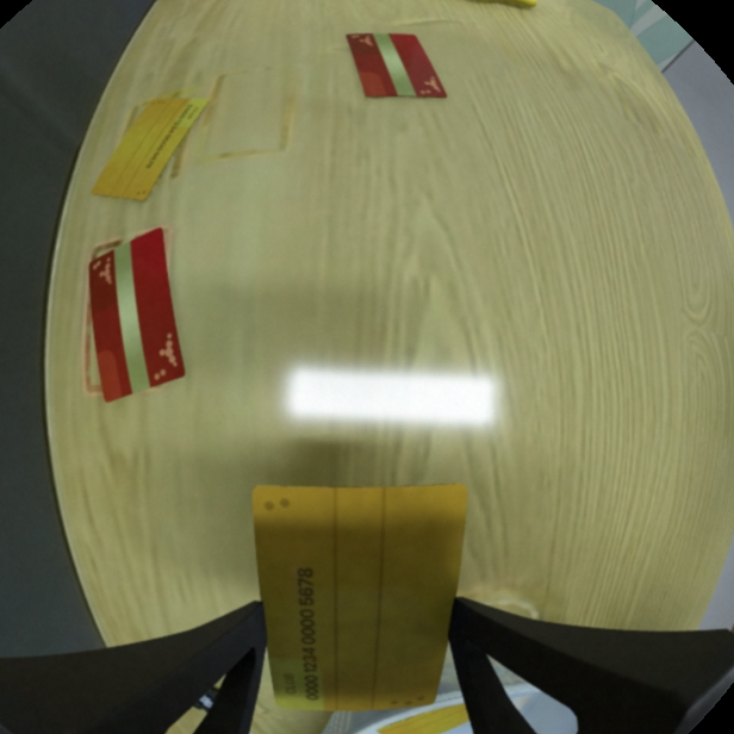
the spot at (446,638) depth from viewpoint	7.7 cm
the red credit card @ (151,337) camera range	14.8 cm
the spot at (399,698) camera range	7.4 cm
